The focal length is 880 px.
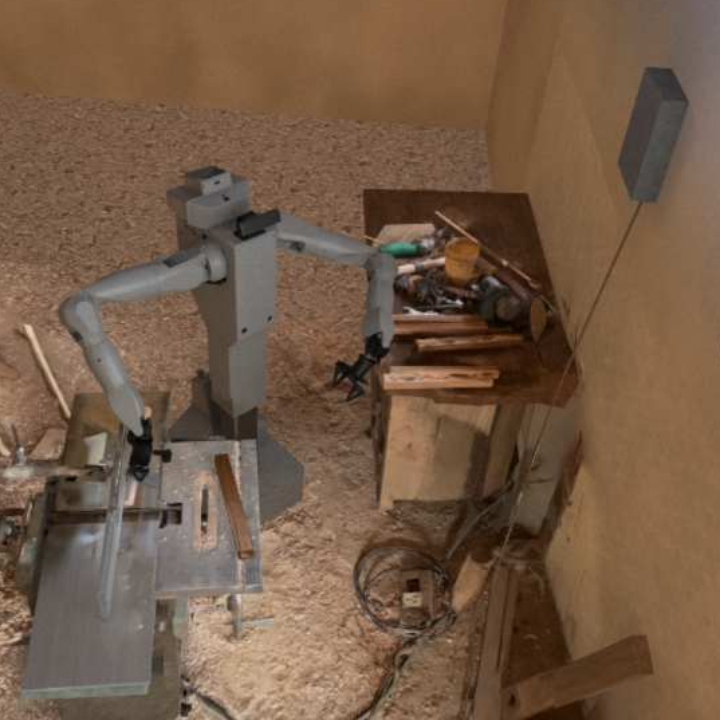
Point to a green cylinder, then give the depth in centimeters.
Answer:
[424,247], 423.8 centimeters

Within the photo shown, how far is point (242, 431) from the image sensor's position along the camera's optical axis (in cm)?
373.1

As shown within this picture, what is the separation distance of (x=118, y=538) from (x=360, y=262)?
137.3 cm

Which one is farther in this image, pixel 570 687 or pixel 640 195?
pixel 570 687

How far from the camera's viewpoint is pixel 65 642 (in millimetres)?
2590

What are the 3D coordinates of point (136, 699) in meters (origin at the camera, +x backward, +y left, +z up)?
(-3.292, 0.845, -1.279)

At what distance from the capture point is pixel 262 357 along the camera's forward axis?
11.574 ft

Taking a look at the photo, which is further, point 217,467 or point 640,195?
point 217,467

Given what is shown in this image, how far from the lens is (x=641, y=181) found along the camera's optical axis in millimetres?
2859

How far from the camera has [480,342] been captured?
3.709 metres

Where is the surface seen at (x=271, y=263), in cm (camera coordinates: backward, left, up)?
(-317.4, 32.1, 35.1)

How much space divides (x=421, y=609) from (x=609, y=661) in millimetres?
981

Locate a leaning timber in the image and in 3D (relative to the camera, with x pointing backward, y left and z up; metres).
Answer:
(518, 704), at (-3.350, -0.600, -1.308)

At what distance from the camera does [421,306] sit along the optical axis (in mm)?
3884

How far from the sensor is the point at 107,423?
3.283 meters

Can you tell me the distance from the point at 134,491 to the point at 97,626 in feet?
1.682

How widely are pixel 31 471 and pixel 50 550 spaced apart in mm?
290

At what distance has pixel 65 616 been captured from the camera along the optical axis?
265.7 cm

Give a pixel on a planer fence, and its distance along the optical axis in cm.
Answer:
(111, 526), 276.9 cm
